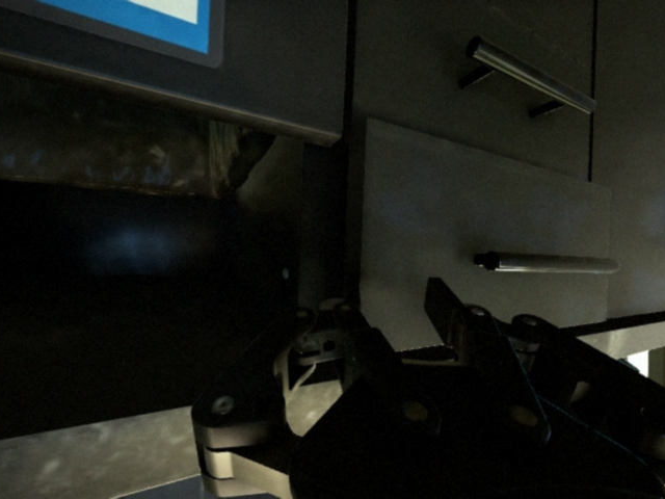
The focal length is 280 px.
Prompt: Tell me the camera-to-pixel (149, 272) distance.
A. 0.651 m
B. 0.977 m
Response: A

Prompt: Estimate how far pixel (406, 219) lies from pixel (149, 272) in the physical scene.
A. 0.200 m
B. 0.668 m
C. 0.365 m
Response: B

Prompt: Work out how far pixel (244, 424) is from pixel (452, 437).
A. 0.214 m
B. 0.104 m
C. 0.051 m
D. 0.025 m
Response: C

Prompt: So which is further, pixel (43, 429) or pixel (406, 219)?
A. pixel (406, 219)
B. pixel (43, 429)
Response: A

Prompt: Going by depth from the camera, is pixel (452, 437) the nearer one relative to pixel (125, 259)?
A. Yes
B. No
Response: A

